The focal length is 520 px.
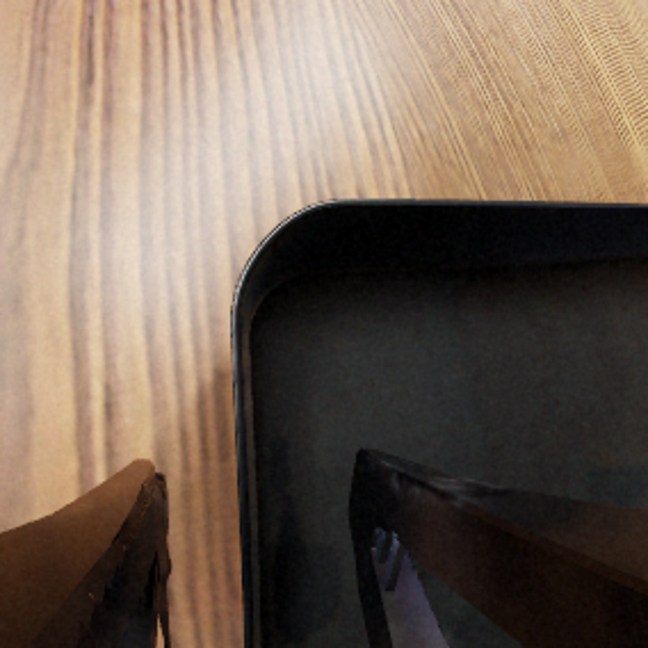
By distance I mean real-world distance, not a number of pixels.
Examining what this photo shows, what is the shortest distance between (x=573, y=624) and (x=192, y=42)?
0.17m

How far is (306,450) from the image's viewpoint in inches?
4.71

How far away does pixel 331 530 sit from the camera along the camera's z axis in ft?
0.39

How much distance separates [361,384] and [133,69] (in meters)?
0.11

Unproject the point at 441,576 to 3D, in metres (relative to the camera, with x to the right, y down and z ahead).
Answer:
(0.014, 0.029, 0.054)

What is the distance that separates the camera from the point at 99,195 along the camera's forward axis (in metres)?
0.13

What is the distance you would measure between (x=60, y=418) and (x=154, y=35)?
0.12 m

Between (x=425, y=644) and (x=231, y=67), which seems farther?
(x=231, y=67)

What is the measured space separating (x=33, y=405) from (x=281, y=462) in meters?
0.06

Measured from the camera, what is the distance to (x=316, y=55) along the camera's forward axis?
15.4 cm

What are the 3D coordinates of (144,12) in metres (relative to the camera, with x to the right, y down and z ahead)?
(-0.055, -0.100, 0.138)

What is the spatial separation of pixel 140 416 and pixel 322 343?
48 mm

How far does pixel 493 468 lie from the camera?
134mm

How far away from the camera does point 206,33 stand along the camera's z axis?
0.14 m

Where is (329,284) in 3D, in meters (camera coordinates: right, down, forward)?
(0.001, -0.010, 0.127)

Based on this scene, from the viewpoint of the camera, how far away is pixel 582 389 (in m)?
0.15

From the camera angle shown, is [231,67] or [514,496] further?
[231,67]

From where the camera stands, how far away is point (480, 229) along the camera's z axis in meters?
0.12

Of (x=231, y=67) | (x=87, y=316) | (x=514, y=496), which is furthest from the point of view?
(x=231, y=67)

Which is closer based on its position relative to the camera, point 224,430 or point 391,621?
point 391,621

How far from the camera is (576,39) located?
0.659ft

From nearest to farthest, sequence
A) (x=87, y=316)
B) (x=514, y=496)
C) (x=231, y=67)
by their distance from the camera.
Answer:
(x=514, y=496)
(x=87, y=316)
(x=231, y=67)

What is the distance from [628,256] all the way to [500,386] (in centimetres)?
7.2
